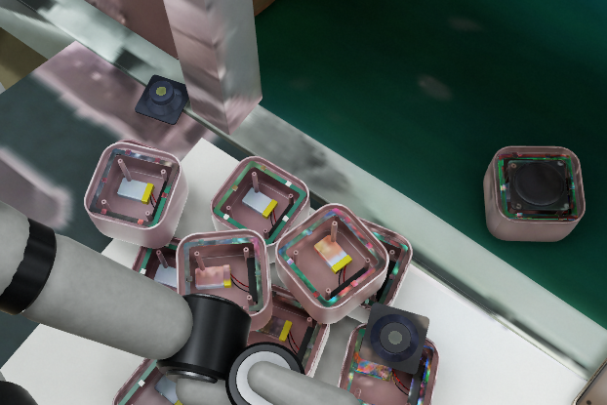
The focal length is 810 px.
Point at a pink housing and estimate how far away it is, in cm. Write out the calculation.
Position in the image: (322, 272)
Edges: (299, 223), (364, 301)
Size in pixels = √((364 - 299)² + (301 - 223)²) = 102 px
True size ≈ 9.1 cm
Depth = focal length · true size / size in pixels = 810 · 9.1 / 102 = 72.3 cm
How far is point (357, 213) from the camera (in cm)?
85.5
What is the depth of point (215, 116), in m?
0.890
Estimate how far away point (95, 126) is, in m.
0.933
